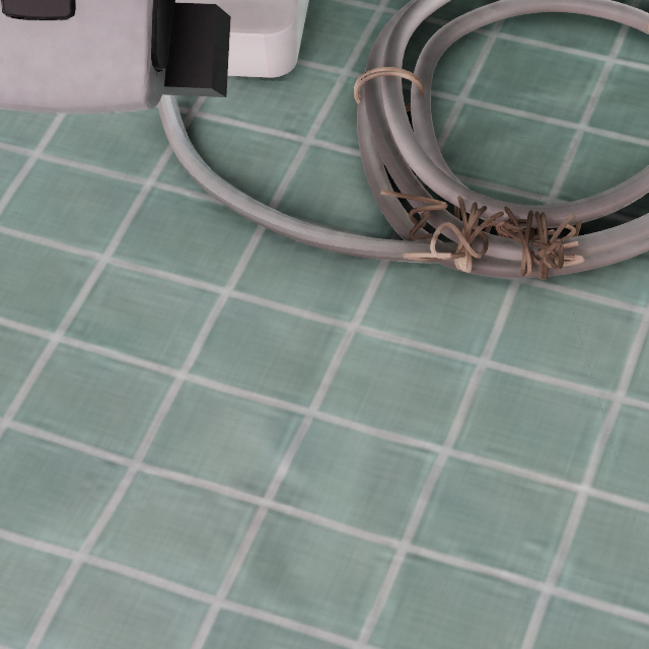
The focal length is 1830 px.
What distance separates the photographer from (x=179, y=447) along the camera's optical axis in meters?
0.608

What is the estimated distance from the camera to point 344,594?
0.570m

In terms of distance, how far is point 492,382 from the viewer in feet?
2.026

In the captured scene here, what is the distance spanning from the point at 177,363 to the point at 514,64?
0.188m

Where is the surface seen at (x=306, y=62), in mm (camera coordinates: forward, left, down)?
(721, 7, -103)

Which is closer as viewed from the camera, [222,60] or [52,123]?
[222,60]

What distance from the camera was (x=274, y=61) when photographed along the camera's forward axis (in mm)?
705

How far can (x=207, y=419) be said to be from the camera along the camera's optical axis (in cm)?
61.5

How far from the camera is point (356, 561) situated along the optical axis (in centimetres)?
57.7

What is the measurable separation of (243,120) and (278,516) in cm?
18.1

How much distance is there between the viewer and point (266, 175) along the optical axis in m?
0.684

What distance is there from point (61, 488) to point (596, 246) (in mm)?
201

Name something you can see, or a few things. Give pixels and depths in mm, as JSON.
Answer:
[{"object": "grey power cord", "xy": [285, 229], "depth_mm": 659}]

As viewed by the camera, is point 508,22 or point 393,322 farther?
point 508,22

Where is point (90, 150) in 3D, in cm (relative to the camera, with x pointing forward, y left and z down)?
(69.7, 8.9, -6.6)

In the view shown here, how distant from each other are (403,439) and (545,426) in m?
0.047

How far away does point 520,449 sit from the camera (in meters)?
0.600

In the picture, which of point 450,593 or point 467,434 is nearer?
point 450,593
